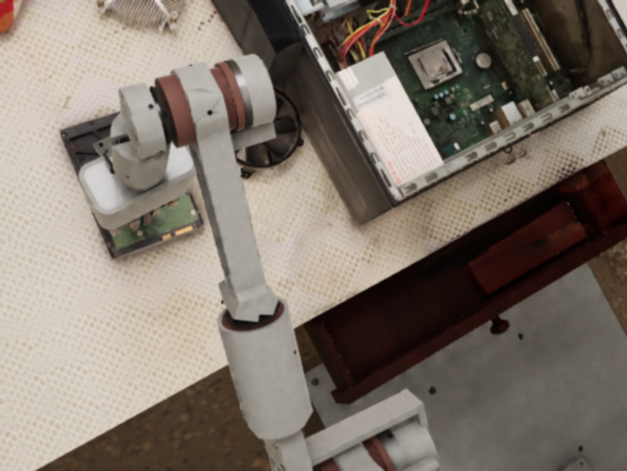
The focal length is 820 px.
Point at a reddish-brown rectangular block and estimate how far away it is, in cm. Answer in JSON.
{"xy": [539, 248], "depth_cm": 106.9}
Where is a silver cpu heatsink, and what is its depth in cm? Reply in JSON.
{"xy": [155, 8], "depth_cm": 90.7}
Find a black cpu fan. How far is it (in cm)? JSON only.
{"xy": [285, 125], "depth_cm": 91.7}
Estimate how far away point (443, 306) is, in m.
1.029
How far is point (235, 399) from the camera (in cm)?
163.1
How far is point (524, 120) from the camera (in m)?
0.885
